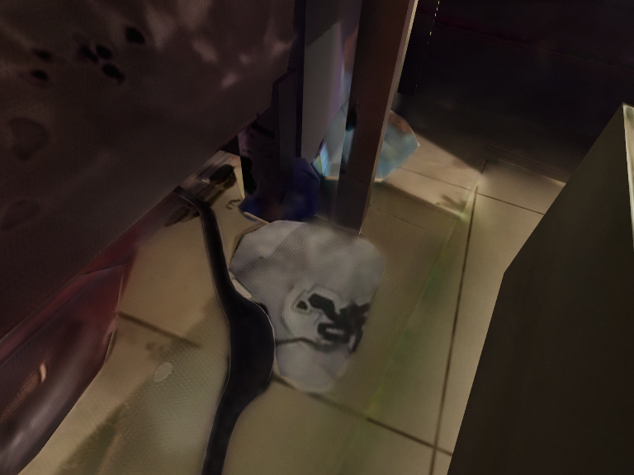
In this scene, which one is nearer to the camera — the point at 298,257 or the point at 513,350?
the point at 513,350

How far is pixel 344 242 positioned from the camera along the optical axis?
480 millimetres

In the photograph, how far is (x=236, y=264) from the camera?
0.45 m

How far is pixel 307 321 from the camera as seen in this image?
0.40m

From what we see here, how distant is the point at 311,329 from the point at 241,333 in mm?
73

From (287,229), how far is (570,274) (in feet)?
1.09

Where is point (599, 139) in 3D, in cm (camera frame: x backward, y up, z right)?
(-31.1, 9.4, 26.8)

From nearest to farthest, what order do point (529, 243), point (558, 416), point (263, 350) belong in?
point (558, 416) < point (263, 350) < point (529, 243)

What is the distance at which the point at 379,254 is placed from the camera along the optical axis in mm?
473

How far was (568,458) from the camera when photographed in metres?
0.14

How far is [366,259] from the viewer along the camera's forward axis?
0.46m

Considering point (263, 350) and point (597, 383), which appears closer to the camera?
point (597, 383)

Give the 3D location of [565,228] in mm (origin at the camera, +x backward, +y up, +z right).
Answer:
(-290, 8, 218)

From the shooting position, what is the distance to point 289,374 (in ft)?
1.18

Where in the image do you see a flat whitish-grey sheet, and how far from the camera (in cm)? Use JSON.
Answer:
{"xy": [292, 261], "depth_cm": 44.6}

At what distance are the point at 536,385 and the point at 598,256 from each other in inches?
3.51

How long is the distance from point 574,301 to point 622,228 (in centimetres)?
5.1

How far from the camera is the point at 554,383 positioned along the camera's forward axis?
0.19 m
